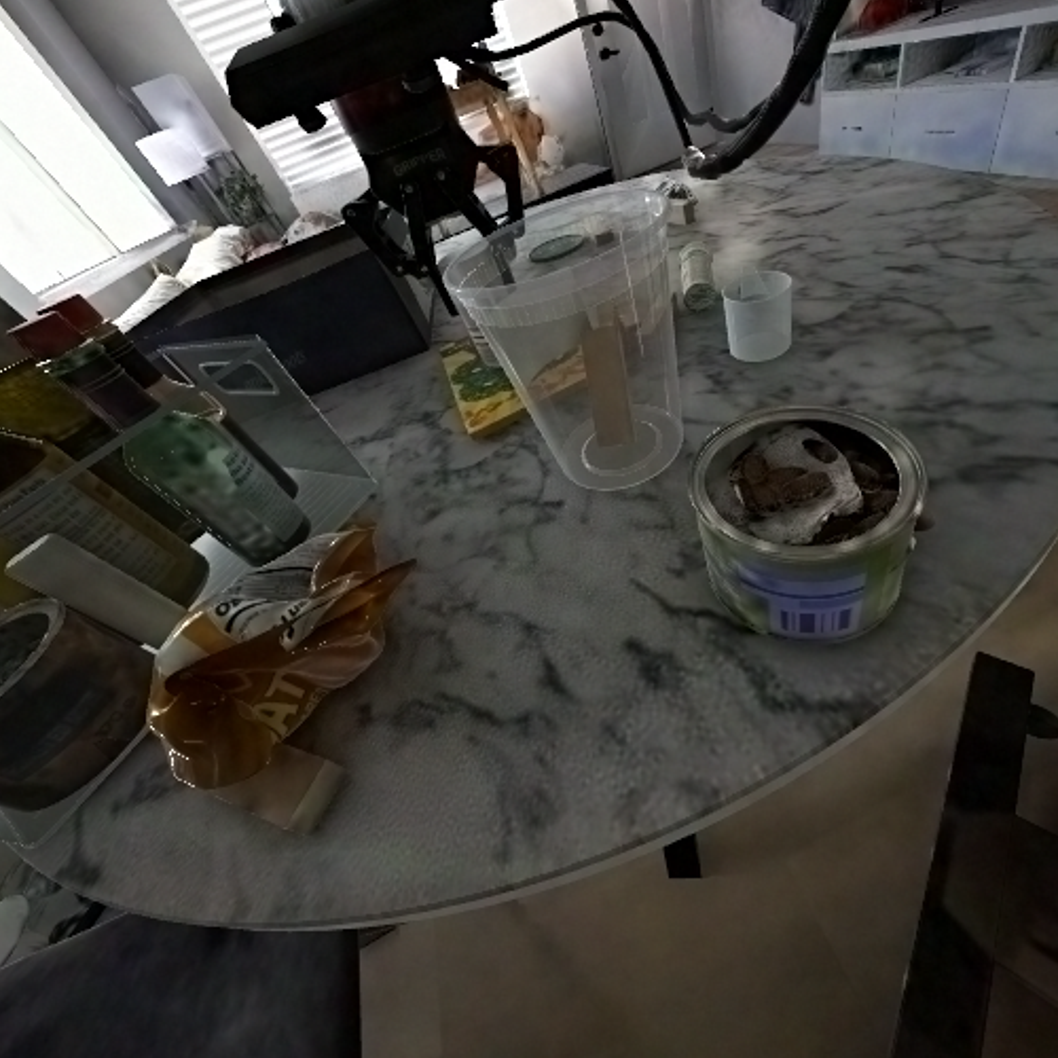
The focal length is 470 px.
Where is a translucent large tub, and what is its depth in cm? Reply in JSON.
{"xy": [540, 288], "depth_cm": 19.5}
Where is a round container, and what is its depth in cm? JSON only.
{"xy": [743, 576], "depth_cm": 18.2}
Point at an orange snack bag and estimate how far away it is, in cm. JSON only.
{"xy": [212, 659], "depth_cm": 17.6}
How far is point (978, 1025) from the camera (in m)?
0.499
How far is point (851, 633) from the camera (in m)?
0.190
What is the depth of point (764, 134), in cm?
17.5
